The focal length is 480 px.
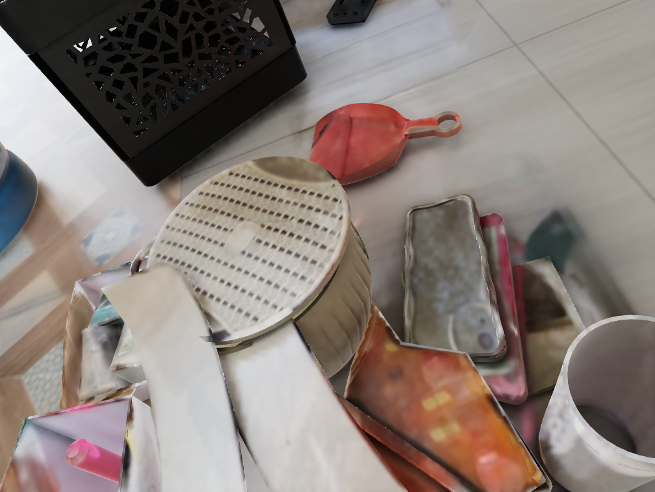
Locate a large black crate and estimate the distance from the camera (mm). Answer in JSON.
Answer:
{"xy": [180, 36], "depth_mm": 588}

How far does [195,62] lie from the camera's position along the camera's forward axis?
0.62 meters

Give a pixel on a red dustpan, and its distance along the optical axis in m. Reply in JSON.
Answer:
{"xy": [357, 148], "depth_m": 0.621}

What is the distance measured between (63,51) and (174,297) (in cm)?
34.4

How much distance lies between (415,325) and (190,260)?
0.20 metres

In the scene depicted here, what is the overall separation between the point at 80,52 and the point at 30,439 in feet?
1.33

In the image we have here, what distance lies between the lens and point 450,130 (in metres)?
0.55

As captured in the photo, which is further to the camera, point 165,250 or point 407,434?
point 165,250

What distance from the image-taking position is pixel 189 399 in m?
0.33

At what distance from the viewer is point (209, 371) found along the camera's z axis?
1.098 ft

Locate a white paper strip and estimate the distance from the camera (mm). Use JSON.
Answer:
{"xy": [187, 448], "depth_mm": 311}

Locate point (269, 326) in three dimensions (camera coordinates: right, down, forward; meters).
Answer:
(-0.040, 0.056, 0.336)

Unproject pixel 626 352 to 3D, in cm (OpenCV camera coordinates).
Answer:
(16.2, 5.7, 26.3)

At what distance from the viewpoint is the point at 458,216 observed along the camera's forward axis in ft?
1.58

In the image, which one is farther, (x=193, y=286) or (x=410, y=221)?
(x=410, y=221)

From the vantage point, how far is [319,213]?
383 millimetres

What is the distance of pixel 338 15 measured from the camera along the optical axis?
0.80 m

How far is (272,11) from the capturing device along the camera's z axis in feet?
2.07

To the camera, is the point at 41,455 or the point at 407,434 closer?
the point at 407,434

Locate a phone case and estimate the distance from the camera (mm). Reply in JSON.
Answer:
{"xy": [441, 229], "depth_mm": 485}

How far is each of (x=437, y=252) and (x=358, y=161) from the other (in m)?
0.19
